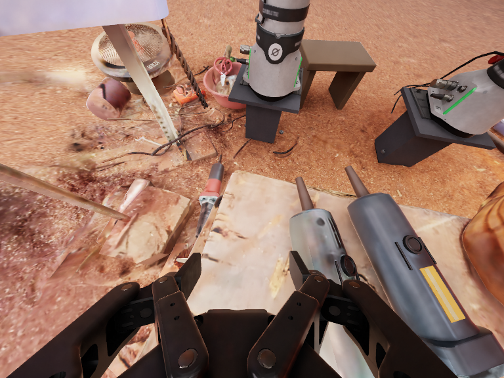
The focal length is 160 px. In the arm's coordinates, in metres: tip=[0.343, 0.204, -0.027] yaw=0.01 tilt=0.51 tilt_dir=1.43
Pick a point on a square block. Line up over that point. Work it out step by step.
Square block: pixel (133, 239)
Spot straight below the gripper: (244, 258)
Error right in the picture ≈ -0.292 m
Error up in the picture ≈ 0.053 m
Picture right, in the arm's axes = (cos(yaw), sin(yaw)) = (cos(0.01), sin(0.01)) = (1.000, 0.010)
Picture up, in the arm's axes = (-sin(yaw), cos(yaw)) = (-0.010, 1.000)
Move = error right · picture right + error up · picture up = -0.292 · (1.000, 0.010) + 0.053 · (-0.010, 1.000) = (-0.293, 0.050) m
Target = tip + move = (0.343, 0.204) + (-0.293, 0.050) = (0.050, 0.254) m
Length of the move = √((-0.293)² + 0.050²) = 0.297 m
Already lined up (within 0.02 m)? 0.297 ≥ 0.02, so no
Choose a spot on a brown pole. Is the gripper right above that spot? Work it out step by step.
Brown pole: pixel (53, 189)
Spot straight below the gripper: (244, 258)
Error right in the picture ≈ -0.311 m
Error up in the picture ≈ 0.104 m
Picture right, in the arm's axes = (cos(yaw), sin(yaw)) = (cos(0.01), sin(0.01)) = (1.000, 0.010)
Picture up, in the arm's axes = (-sin(yaw), cos(yaw)) = (-0.010, 1.000)
Move = error right · picture right + error up · picture up = -0.311 · (1.000, 0.010) + 0.104 · (-0.010, 1.000) = (-0.312, 0.101) m
Target = tip + move = (0.343, 0.204) + (-0.312, 0.101) = (0.031, 0.305) m
Length of the move = √((-0.312)² + 0.101²) = 0.328 m
Lined up (within 0.02 m)? 0.328 ≥ 0.02, so no
